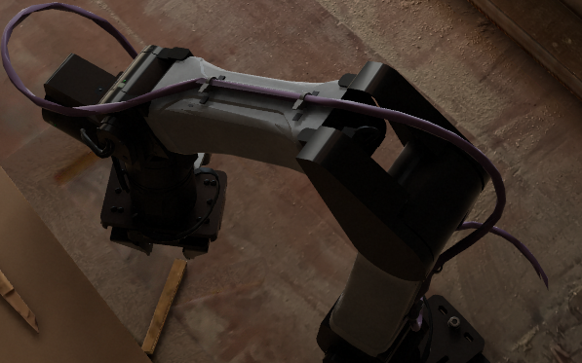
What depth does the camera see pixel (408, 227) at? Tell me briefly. Around 40.6 inches.
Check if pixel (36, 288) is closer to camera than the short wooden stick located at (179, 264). Yes
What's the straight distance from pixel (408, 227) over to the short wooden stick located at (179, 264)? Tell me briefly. approx 19.2 inches
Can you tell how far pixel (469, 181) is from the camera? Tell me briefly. That's 41.6 inches.
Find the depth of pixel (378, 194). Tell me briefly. Depth: 40.1 inches.
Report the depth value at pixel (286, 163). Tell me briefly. 42.8 inches from the camera.
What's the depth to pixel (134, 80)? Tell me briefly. Roughly 46.3 inches.
